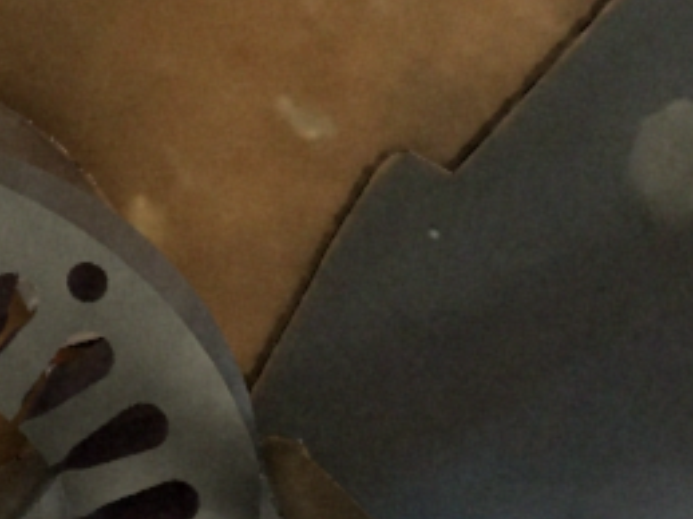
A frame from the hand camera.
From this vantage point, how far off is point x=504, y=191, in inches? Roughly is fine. The depth is 8in.
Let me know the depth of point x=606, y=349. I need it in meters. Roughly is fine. Approximately 0.21m.
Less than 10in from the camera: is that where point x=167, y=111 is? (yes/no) yes
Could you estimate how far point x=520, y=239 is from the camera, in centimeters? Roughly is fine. 20cm from the camera.
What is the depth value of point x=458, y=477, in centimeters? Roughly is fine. Looks like 20cm.
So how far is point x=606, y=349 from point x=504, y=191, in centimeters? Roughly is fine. Around 5cm.
